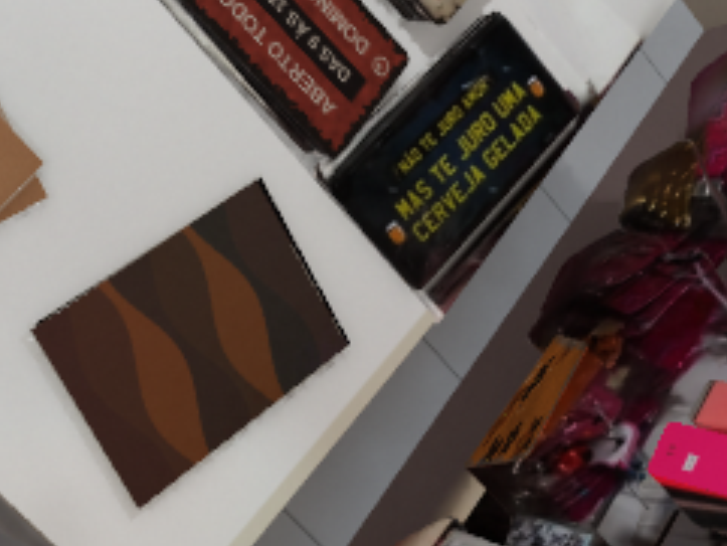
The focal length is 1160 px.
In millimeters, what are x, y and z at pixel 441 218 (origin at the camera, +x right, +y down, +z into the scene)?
(84, -61, 1322)

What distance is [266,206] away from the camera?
1.19 metres

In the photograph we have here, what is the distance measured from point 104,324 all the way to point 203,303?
10.9 cm

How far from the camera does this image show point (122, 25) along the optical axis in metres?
1.12

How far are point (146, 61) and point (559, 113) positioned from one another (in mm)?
536

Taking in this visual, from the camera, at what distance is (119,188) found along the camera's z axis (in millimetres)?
1107

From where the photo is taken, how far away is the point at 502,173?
1377 mm

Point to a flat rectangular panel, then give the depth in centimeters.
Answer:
(182, 315), 112.9 centimeters

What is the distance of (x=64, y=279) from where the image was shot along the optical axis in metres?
1.07

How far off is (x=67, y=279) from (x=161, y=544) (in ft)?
0.90

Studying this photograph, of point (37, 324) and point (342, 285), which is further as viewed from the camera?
point (342, 285)

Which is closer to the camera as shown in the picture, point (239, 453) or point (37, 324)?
point (37, 324)

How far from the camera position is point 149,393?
3.620 feet

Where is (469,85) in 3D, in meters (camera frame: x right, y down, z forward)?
(0.117, -0.213, 1.357)

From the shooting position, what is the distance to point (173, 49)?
1.15 metres

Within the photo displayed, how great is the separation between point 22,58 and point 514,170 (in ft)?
1.96

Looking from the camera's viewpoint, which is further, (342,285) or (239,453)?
(342,285)

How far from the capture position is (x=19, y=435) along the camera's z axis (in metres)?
1.03
